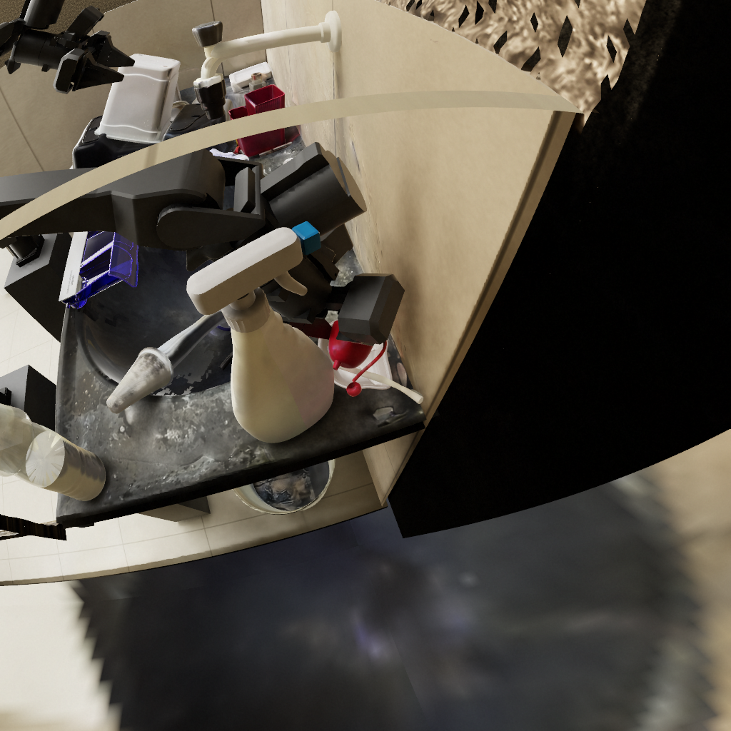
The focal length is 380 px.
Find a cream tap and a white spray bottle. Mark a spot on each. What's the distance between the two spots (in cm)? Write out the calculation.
Cream tap: at (210, 88), depth: about 30.2 cm
White spray bottle: at (298, 377), depth: about 32.6 cm
Difference across the image: about 31.8 cm
Depth difference = 32.6 - 30.2 = 2.4 cm
Straight-line distance = sqrt(difference across the image^2 + depth difference^2) = sqrt(31.8^2 + 2.4^2) = 31.9 cm
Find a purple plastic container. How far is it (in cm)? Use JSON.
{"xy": [103, 272], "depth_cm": 52.6}
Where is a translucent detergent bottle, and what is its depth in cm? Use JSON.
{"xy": [51, 452], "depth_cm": 28.8}
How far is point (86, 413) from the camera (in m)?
0.427
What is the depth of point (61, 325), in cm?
70.8
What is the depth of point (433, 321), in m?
0.319
